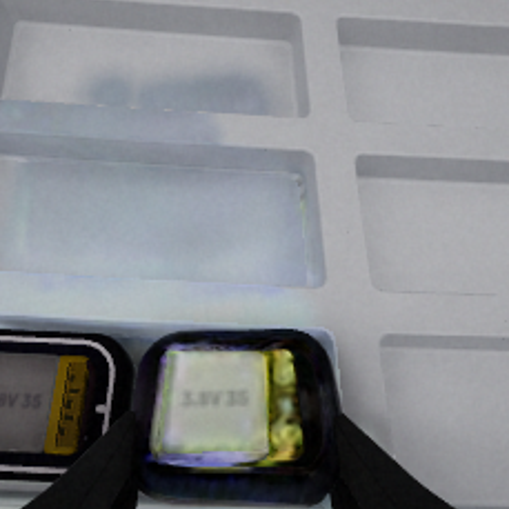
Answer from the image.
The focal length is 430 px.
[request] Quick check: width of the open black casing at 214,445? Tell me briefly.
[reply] Somewhere near 4.6cm.
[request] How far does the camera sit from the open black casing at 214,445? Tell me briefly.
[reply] That's 9.4cm.
